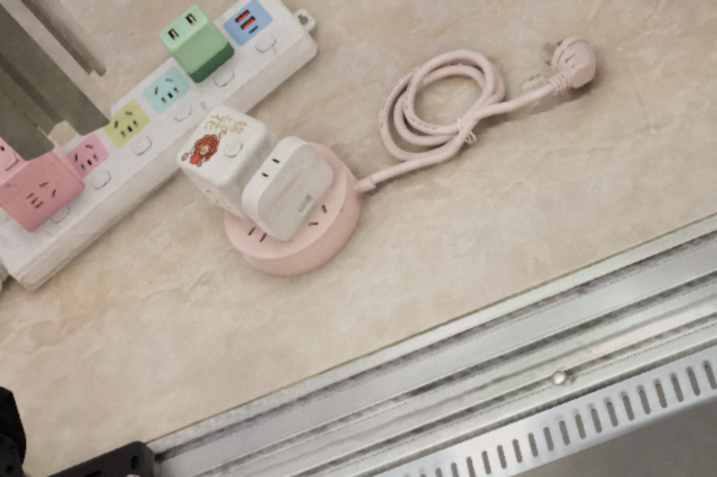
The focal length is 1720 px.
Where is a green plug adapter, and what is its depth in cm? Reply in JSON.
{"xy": [207, 42], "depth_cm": 133.0}
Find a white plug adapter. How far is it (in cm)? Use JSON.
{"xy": [288, 207], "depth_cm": 122.3}
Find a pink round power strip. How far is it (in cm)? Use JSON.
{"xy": [310, 254], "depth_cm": 124.2}
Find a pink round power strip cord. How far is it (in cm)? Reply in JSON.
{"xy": [568, 63], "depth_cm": 120.0}
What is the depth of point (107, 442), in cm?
127.2
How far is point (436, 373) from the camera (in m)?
1.172
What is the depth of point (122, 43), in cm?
146.4
